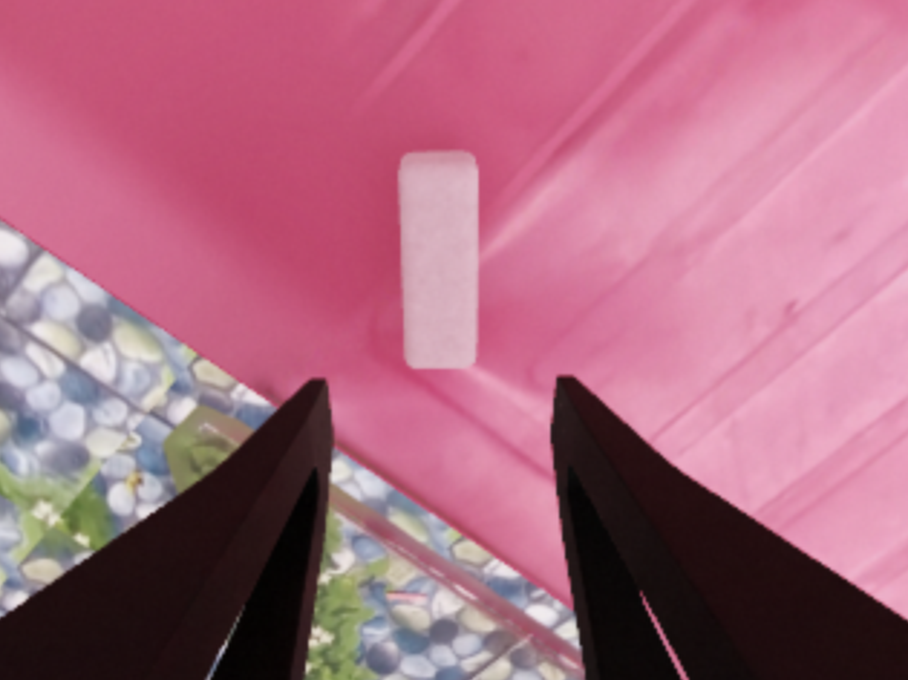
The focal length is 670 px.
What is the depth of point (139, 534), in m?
0.07
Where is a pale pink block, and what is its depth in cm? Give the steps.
Pixel: (442, 217)
Opposite edges: (438, 152), (438, 368)
Apparent size = 368 − 152 = 216 px
True size ≈ 5.0 cm
Depth = focal length × true size / apparent size = 670 × 5.0 / 216 = 15.5 cm
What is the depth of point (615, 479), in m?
0.08
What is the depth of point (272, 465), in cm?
8.1
